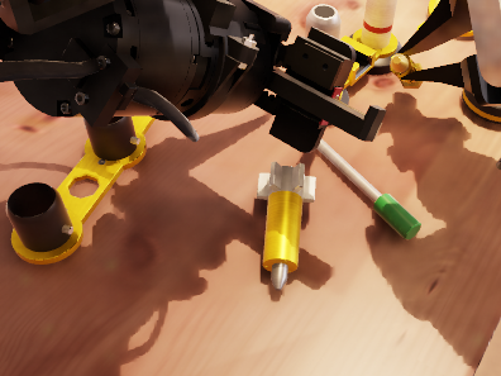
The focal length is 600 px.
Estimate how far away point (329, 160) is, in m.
0.395
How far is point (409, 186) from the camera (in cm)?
39.2
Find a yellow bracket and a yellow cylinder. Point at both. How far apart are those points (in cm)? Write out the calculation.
Yellow bracket: at (58, 236), depth ≈ 33.1 cm
Yellow cylinder: at (277, 186), depth ≈ 34.7 cm
Offset across the image ≈ 12.2 cm
Depth offset = 34.7 - 33.1 = 1.6 cm
Straight-line distance = √(offset across the image² + depth offset²) = √(12.2² + 1.6²) = 12.3 cm
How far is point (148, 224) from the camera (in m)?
0.358
